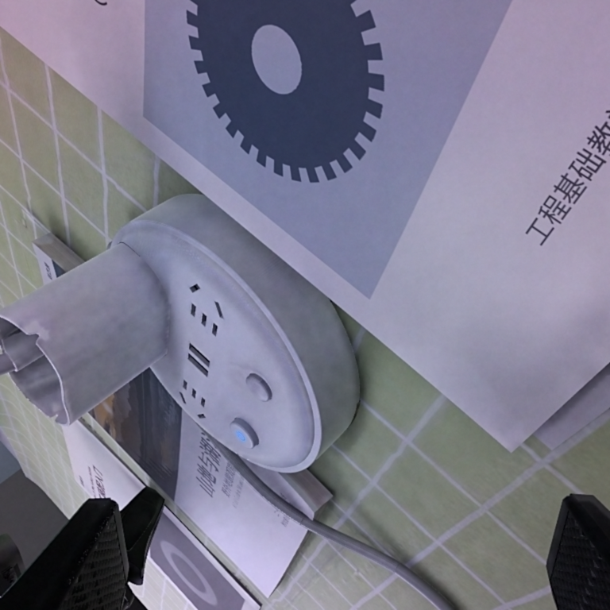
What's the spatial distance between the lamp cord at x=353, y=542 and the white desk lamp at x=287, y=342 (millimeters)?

Around 146 millimeters, point to point.

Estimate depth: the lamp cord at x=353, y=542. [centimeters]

The camera is 32.4 centimeters from the lamp cord at x=353, y=542.

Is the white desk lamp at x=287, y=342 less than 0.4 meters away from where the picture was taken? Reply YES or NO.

YES

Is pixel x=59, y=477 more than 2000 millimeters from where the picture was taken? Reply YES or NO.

NO

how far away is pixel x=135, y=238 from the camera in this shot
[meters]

That's 0.263 meters.

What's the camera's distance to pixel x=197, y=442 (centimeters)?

Roughly 39.2 centimeters from the viewpoint.

